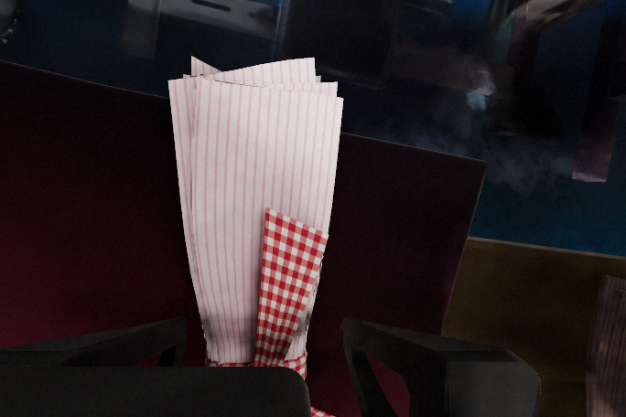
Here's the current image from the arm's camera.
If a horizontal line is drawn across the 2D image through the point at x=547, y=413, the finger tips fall above it.
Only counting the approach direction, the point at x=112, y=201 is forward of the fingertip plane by 0.3 inches.
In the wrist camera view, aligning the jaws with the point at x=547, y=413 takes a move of 8.3 inches right and 4.2 inches down.
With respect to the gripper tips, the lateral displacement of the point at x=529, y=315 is 7.4 inches right.
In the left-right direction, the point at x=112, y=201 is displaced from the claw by 2.9 inches left.
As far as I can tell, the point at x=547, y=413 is 8.4 inches from the camera.
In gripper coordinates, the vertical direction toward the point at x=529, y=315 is down.
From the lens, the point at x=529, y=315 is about 8.1 inches away.
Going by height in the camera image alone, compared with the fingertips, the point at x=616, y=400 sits lower.
